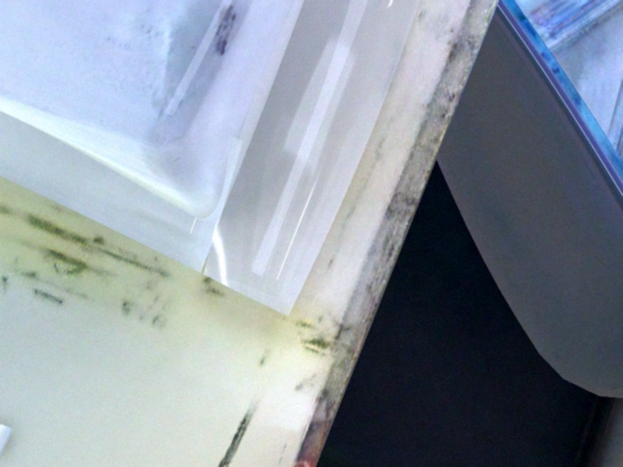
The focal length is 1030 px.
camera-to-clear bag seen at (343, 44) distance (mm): 585
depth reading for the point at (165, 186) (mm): 537
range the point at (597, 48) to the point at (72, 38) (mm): 681
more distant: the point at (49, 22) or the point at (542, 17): point at (542, 17)
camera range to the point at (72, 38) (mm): 477
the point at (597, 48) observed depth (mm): 1023
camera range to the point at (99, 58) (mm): 472
